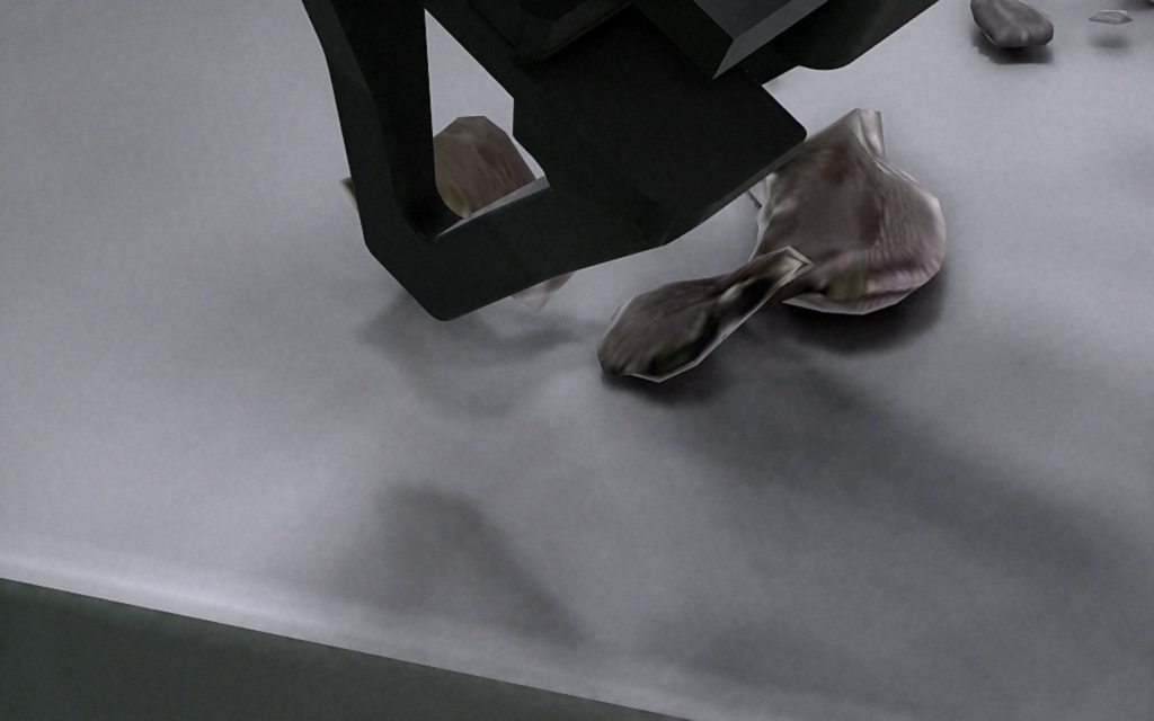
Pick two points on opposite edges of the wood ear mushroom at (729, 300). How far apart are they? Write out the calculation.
Real size ≈ 3.0 cm
Edge pixels: (599, 361), (813, 262)
Size in the image = √((813 − 599)² + (361 − 262)²) = 236 px
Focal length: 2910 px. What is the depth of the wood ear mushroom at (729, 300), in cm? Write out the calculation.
Distance = focal length × real size ÷ size in the image = 2910 × 3.0 ÷ 236 = 37.0 cm
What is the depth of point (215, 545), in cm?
34.9
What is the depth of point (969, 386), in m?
0.37
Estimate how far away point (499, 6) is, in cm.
27.6
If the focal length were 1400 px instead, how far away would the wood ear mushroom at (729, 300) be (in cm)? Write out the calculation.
Distance = focal length × real size ÷ size in the image = 1400 × 3.0 ÷ 236 = 17.8 cm
